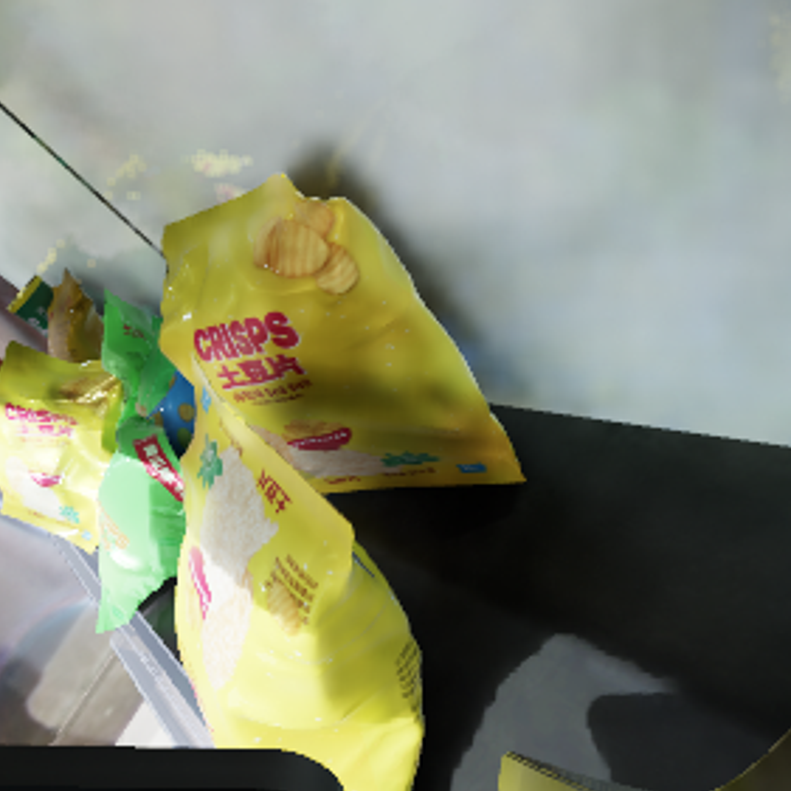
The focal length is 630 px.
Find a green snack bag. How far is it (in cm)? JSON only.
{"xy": [128, 575], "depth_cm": 56.5}
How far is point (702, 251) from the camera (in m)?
0.219
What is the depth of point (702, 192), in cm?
19.9
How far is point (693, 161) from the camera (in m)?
0.192
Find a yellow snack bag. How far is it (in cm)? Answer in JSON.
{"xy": [302, 671], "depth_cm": 22.1}
